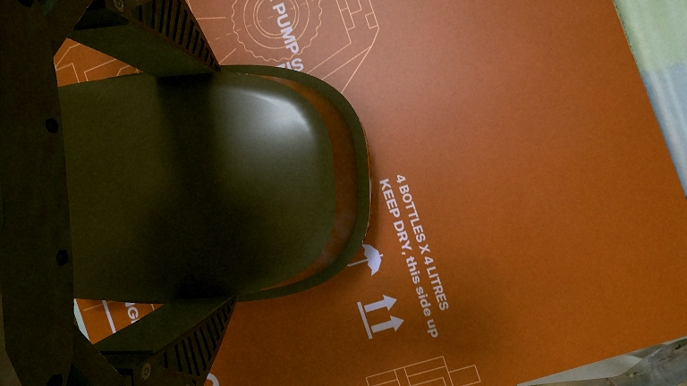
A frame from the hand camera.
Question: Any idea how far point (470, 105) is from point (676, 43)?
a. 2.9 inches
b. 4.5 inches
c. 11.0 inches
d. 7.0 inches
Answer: b

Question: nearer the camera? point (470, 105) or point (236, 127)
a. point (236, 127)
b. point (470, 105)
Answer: a

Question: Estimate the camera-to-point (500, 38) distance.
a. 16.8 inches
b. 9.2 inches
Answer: b

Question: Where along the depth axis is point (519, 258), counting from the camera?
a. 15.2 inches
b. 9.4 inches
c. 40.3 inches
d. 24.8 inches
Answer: b

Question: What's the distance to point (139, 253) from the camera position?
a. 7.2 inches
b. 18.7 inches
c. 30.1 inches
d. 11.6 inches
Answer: a

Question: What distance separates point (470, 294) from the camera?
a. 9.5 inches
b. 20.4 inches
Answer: a

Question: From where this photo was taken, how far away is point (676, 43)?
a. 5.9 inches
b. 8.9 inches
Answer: b

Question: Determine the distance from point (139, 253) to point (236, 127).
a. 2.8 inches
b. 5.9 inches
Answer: a

